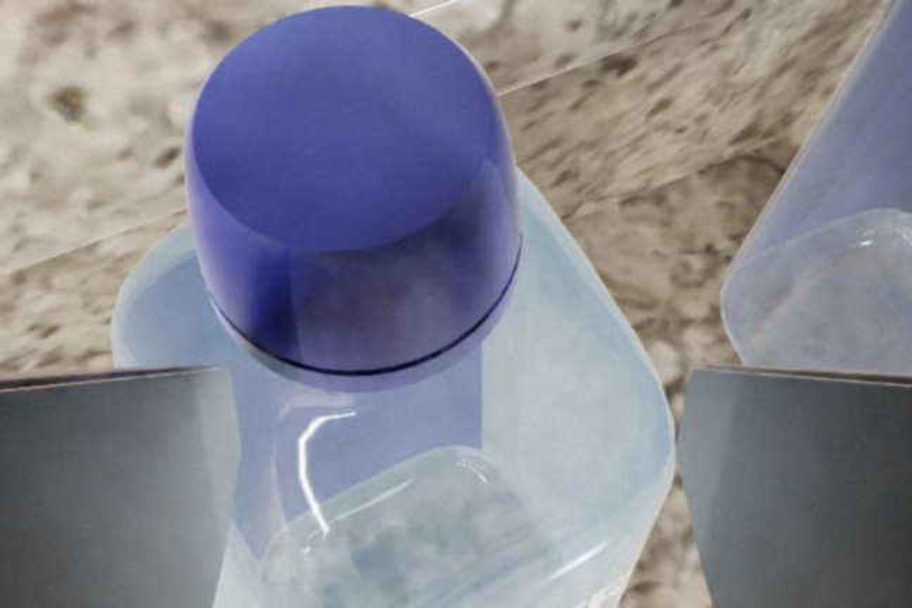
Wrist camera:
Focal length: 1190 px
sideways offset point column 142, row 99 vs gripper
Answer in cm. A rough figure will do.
5 cm left
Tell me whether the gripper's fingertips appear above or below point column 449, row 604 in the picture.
above
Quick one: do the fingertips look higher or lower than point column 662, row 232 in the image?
lower
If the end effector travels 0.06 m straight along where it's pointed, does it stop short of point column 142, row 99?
yes
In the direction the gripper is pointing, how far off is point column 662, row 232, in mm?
158 mm
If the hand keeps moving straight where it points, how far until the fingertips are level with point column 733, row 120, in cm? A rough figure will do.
17 cm
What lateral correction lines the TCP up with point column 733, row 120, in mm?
71 mm right
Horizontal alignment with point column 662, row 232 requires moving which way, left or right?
right
